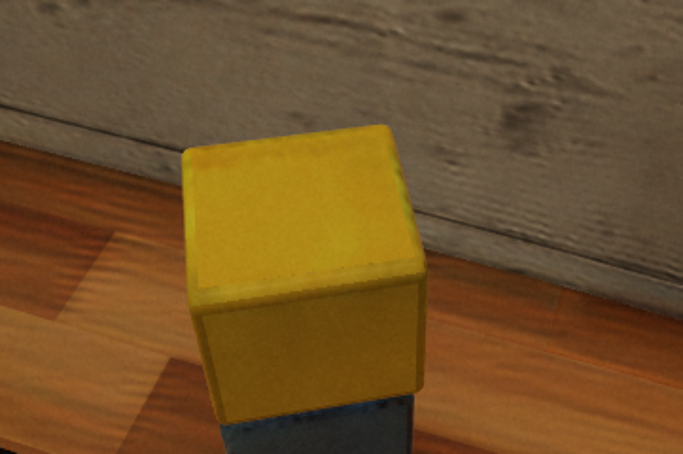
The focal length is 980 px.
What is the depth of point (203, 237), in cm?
12.4
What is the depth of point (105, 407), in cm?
22.2
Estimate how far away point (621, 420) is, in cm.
22.3
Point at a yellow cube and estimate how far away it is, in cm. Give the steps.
Position in the image: (318, 345)
Opposite edges: (282, 136), (328, 408)
Apparent size = sqrt((328 - 282)^2 + (408 - 136)^2) = 276 px
True size: about 3.9 cm
Depth = focal length * true size / apparent size = 980 * 3.9 / 276 = 13.8 cm
